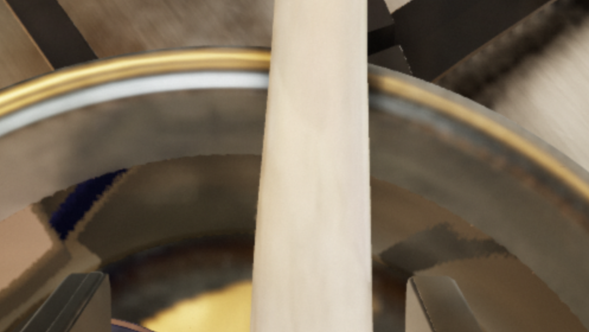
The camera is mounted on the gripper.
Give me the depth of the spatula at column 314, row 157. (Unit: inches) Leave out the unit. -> 5.6
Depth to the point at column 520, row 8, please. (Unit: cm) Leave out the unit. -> 30.7
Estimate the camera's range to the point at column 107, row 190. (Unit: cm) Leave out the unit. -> 19.3
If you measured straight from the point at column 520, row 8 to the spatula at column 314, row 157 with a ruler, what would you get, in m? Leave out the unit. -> 0.185
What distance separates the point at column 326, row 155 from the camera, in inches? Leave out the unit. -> 5.6
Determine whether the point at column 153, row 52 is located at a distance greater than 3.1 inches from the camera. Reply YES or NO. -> YES
